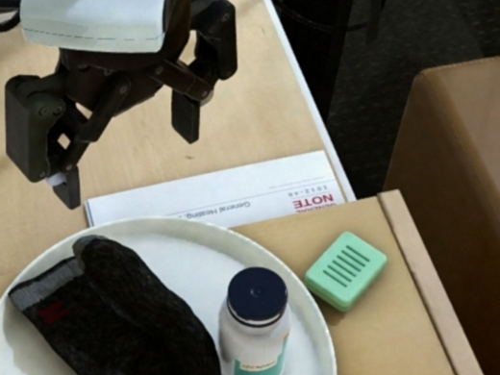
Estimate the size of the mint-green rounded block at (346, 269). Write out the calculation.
True size ≈ 5.8 cm
Edge pixels: (321, 298), (369, 244)
Size in pixels = √((369 - 321)² + (298 - 244)²) = 72 px
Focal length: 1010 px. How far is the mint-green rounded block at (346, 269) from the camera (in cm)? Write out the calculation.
Distance from the camera = focal length · true size / size in pixels = 1010 · 5.8 / 72 = 81.4 cm
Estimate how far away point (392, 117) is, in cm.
181.0
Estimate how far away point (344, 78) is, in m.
1.863
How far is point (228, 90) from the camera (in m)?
0.950
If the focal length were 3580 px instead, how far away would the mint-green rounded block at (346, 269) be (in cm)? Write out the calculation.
Distance from the camera = focal length · true size / size in pixels = 3580 · 5.8 / 72 = 288.4 cm
